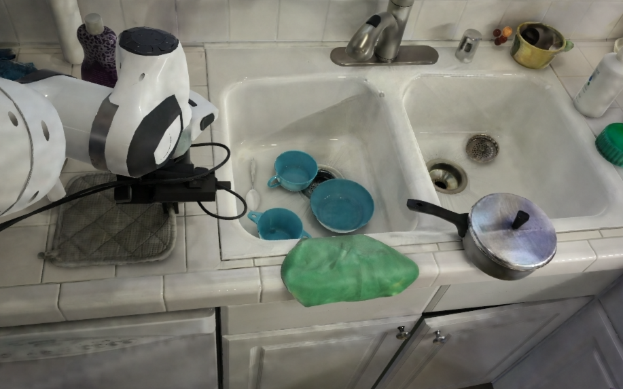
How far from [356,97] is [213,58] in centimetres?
34.1

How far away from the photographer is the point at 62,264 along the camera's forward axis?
0.854 metres

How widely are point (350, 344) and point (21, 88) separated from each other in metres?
0.938

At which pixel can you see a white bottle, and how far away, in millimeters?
(591,105), 1213 millimeters

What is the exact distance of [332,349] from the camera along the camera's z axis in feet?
3.918

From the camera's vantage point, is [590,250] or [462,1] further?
[462,1]

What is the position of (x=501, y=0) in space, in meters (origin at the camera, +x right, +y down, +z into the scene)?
(0.448, -0.459, 1.272)

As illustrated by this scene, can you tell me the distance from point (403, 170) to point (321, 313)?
34.2 cm

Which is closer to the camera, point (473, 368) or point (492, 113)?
point (492, 113)

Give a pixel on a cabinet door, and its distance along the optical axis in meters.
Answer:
[433, 355], 1.301 meters

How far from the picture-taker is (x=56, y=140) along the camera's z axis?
40.7 cm

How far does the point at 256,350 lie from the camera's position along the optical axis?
1133 mm

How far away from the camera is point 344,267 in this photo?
889 millimetres

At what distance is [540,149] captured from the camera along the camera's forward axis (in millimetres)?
1316

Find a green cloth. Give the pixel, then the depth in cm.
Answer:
(313, 269), 89.7 cm

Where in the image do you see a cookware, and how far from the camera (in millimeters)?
[519, 222], 907 millimeters

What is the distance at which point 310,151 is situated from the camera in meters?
1.335

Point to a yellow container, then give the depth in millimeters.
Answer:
(539,45), 1359 millimeters

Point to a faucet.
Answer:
(370, 31)

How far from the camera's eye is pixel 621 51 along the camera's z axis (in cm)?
112.7

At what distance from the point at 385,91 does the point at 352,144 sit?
0.581 feet

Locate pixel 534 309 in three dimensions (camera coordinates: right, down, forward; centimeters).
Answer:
(49.0, 25.4, 117.9)

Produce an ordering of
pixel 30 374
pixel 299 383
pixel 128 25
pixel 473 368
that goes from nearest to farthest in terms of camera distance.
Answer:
1. pixel 30 374
2. pixel 128 25
3. pixel 299 383
4. pixel 473 368
